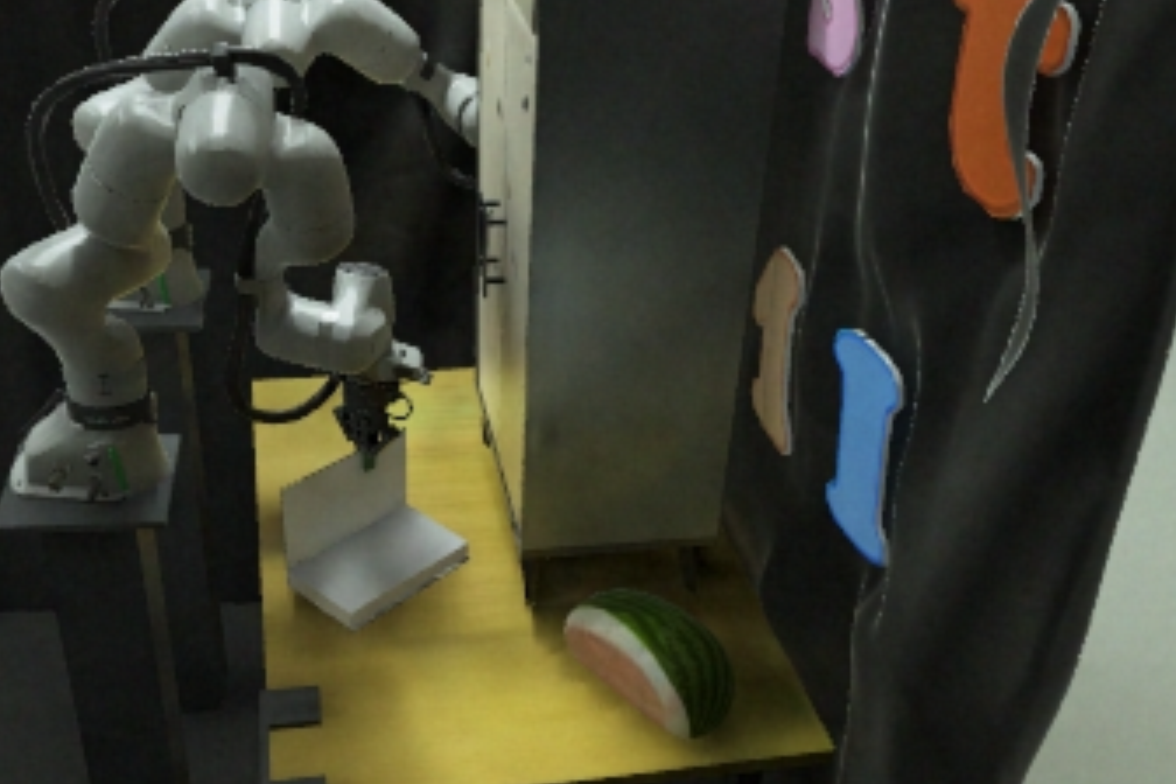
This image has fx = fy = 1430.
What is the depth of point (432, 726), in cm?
207.1
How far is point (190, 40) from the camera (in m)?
2.270
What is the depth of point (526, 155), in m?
1.935
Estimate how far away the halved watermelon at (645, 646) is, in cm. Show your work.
Real span ≈ 27.4 cm
Edge pixels: (586, 598), (727, 713)
Span in the image = sqrt((727 - 586)^2 + (713 - 598)^2) = 182 px
Distance = focal length * real span / span in the image = 1430 * 27.4 / 182 = 215.3 cm
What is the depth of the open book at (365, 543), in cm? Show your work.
Real span ≈ 24.4 cm
Edge pixels: (325, 469), (398, 603)
Span in the image = sqrt((398 - 325)^2 + (603 - 469)^2) = 153 px
Distance = focal length * real span / span in the image = 1430 * 24.4 / 153 = 228.1 cm
